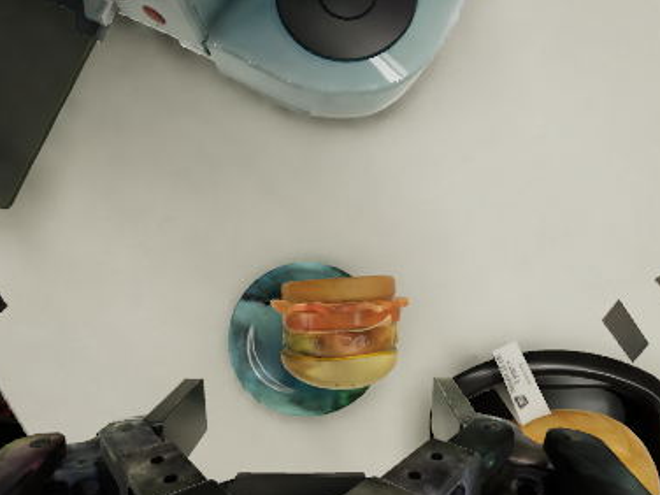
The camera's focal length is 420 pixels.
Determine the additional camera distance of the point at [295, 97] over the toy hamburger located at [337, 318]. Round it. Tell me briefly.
Estimated 3in.
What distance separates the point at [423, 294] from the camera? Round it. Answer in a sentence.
It's roughly 11in from the lens.
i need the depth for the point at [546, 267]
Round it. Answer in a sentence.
It's about 11in away.
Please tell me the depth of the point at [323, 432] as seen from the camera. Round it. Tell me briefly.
About 11in.
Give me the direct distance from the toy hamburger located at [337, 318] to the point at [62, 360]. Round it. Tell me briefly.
About 8in.
